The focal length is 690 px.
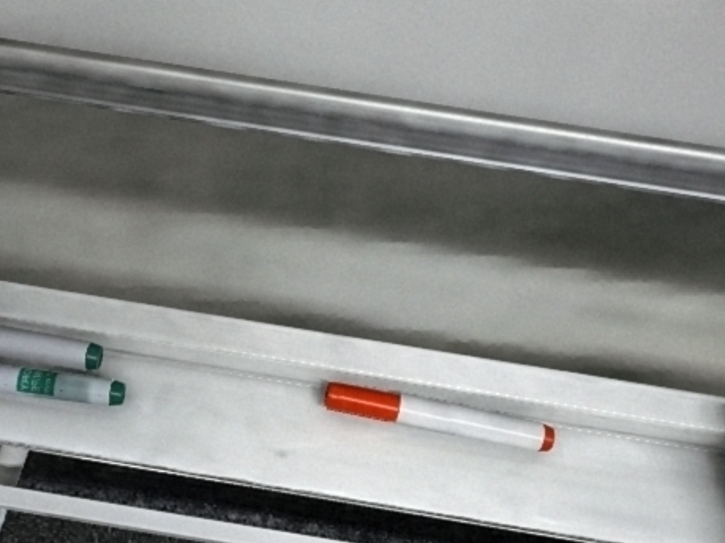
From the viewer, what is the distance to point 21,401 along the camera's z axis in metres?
0.38

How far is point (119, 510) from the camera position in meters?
0.77

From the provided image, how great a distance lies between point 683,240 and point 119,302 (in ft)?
1.94

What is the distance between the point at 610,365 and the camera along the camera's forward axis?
0.98 m

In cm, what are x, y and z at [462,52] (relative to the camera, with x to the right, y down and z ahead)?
(2.8, -6.5, 22.4)

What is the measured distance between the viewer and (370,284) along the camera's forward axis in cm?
85.8

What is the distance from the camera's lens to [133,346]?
405 mm

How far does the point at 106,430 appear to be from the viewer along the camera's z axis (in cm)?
38.1

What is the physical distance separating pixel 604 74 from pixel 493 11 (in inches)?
1.63

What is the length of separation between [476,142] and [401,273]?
1.944 ft

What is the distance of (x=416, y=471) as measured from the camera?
409 millimetres

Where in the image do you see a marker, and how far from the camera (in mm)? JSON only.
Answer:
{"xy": [109, 389], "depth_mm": 380}

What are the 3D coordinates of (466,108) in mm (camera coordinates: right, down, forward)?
(32, -52, 240)

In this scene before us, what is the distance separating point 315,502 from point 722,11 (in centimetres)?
95.0

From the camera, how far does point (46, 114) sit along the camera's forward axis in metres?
0.66
